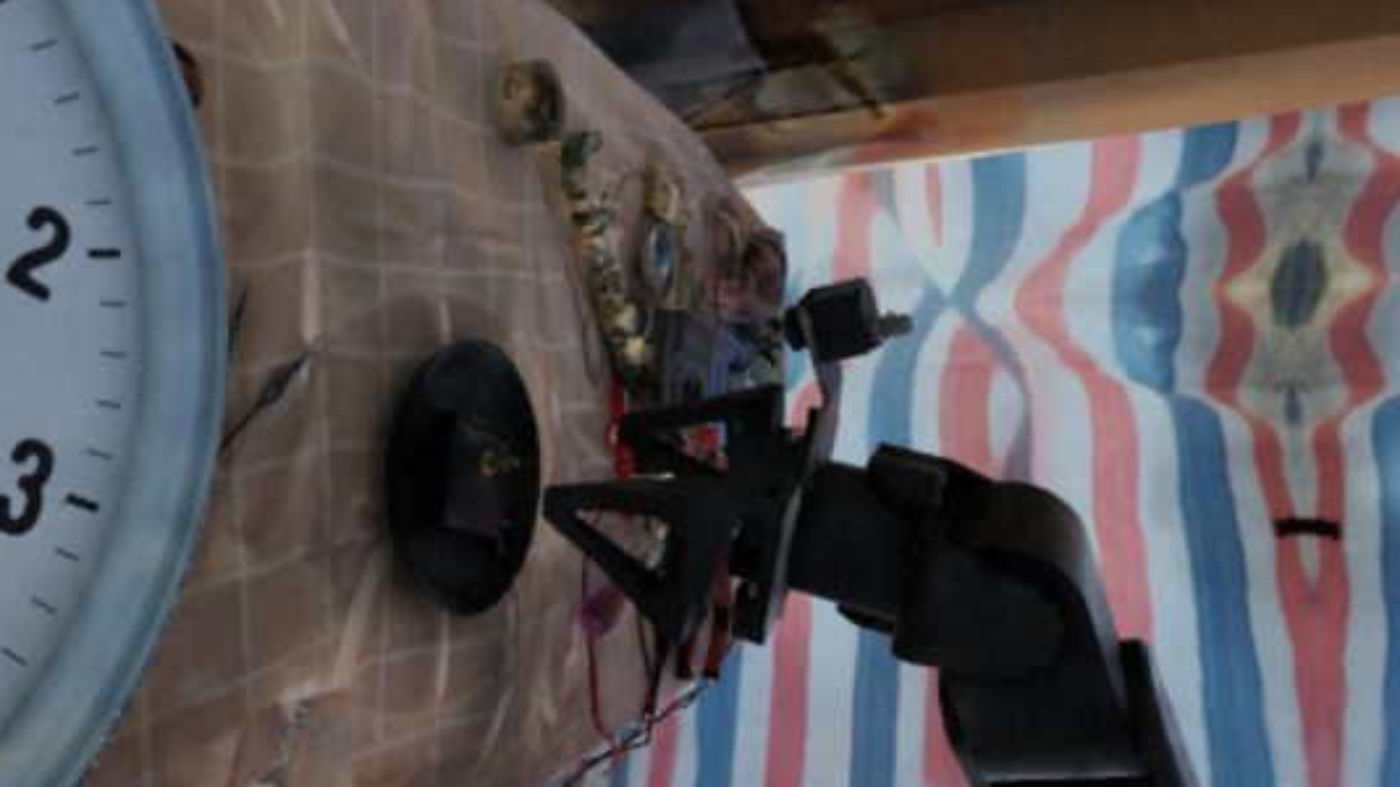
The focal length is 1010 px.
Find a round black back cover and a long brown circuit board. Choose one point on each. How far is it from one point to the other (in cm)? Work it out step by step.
Round black back cover: pixel (426, 452), depth ~ 45.5 cm
Long brown circuit board: pixel (588, 250), depth ~ 59.5 cm
Offset in the image plane ~ 13.5 cm
Depth offset = 59.5 - 45.5 = 14.0 cm
Straight-line distance = sqrt(offset in the image plane**2 + depth offset**2) = sqrt(13.5**2 + 14.0**2) = 19.4 cm
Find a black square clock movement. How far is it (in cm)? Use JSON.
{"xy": [470, 510], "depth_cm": 46.6}
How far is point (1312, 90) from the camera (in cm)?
104.2
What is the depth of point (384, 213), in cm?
43.2
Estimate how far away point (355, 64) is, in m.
0.416
